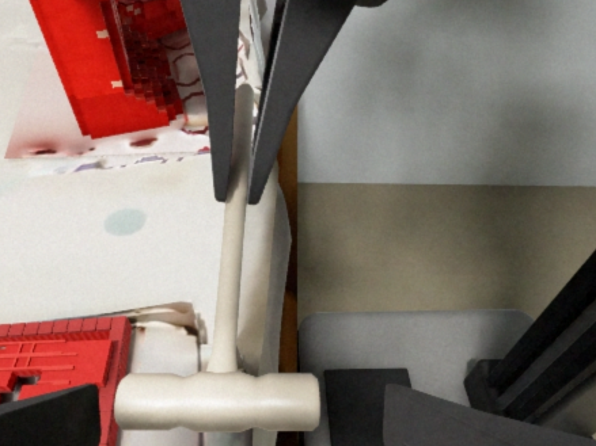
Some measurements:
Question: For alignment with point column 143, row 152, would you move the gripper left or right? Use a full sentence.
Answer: To bring the tool in line with point column 143, row 152, nudge it left.

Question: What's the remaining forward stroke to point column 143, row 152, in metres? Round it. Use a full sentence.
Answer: To be level with point column 143, row 152, the gripper must still advance 0.26 m.

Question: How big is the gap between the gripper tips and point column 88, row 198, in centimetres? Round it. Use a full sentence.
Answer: Point column 88, row 198 sits 25 cm from the gripper's fingertips.

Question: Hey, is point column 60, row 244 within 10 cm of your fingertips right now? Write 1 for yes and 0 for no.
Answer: 0

